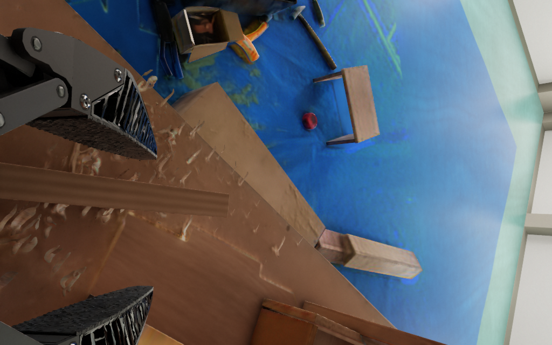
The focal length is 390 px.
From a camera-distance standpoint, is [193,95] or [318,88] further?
[318,88]

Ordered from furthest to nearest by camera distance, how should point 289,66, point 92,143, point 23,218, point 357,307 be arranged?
1. point 289,66
2. point 357,307
3. point 23,218
4. point 92,143

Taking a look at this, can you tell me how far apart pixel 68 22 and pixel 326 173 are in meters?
1.425

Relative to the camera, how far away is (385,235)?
203.5 centimetres

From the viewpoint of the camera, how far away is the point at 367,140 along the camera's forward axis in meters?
1.950

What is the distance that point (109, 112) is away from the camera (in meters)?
0.146

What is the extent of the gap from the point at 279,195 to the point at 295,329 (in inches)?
30.72

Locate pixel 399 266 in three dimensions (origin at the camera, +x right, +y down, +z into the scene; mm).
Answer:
(606, 462, 1936)

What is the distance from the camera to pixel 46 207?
34.6cm

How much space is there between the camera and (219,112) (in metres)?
1.113

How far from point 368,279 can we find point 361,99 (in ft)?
2.861

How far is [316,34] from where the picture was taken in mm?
1708

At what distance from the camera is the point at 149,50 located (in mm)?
1169

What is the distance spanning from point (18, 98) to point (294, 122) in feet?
4.949

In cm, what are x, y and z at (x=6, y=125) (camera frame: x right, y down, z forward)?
(-6.7, -1.2, 9.8)

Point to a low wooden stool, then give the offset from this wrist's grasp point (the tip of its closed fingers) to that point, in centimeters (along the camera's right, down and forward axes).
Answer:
(350, 76), offset (36.4, -41.1, 138.6)

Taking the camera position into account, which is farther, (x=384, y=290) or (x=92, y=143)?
(x=384, y=290)

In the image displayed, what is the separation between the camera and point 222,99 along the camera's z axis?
3.697 ft
